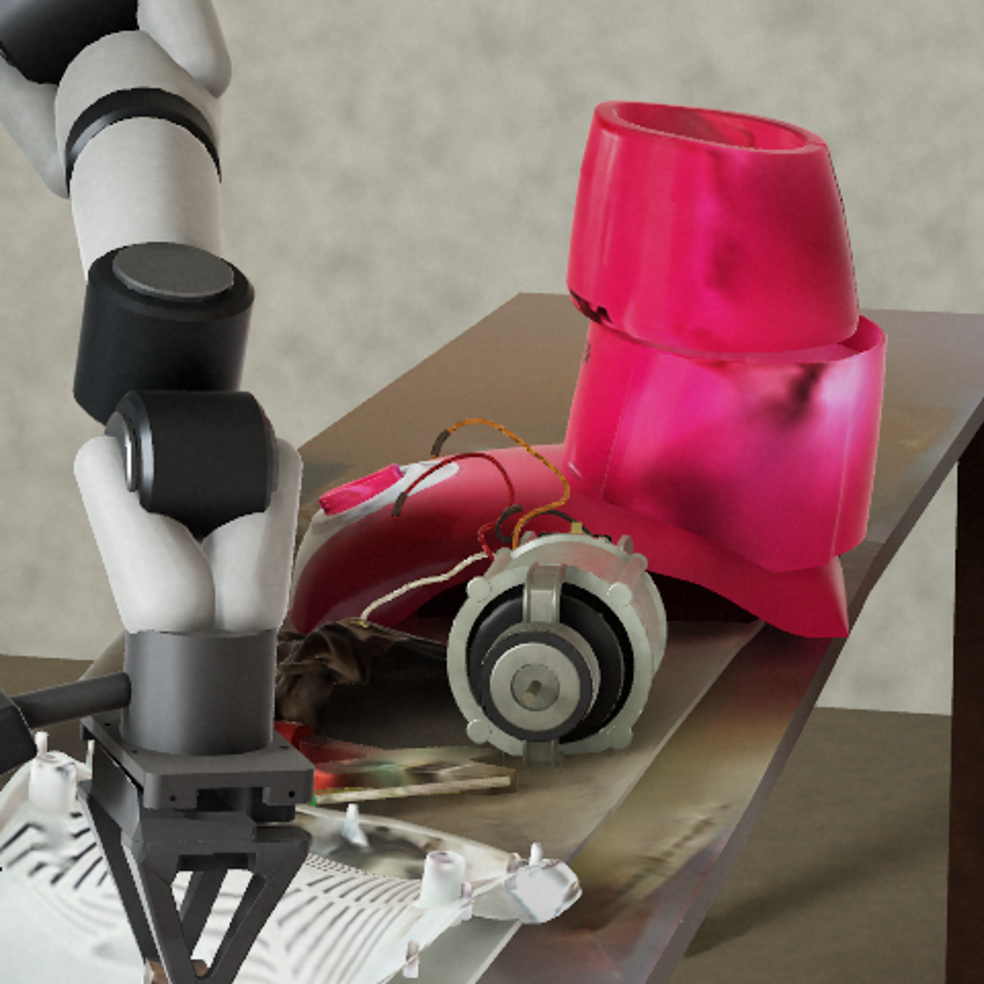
Query: What is the depth value of the green handled screwdriver at [470, 784]?
Result: Approximately 204 centimeters.
Query: Is the electric motor at [523, 628] more than 5 centimeters in width?
Result: Yes.
Query: If I'm looking through this camera, how far away is the electric motor at [523, 628]?
Result: Approximately 208 centimeters.
Query: what's the real distance the electric motor at [523, 628] to the green handled screwdriver at [470, 784]
Result: Approximately 8 centimeters.
